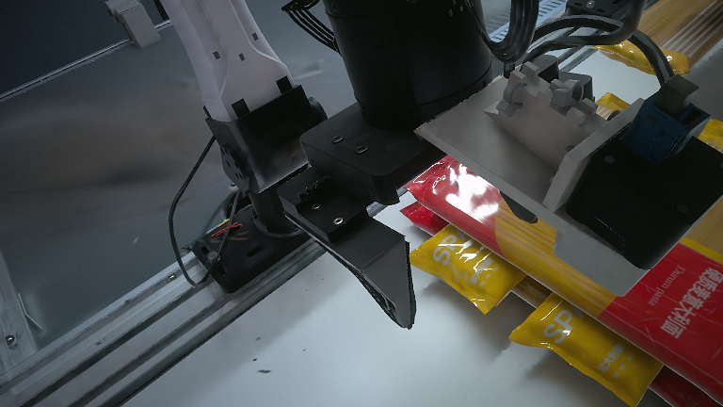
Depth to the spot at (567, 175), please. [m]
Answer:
0.15
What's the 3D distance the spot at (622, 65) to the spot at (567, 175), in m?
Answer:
0.58
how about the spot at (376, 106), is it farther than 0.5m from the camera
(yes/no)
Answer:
no
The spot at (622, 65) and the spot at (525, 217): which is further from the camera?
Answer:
spot at (622, 65)
